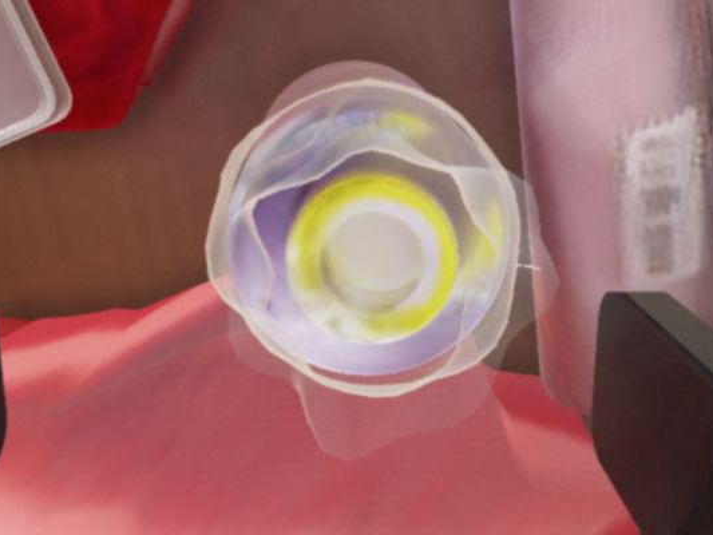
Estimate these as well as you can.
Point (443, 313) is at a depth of 14cm.
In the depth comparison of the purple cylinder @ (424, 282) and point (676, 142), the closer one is the purple cylinder @ (424, 282).
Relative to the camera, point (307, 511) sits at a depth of 18cm.
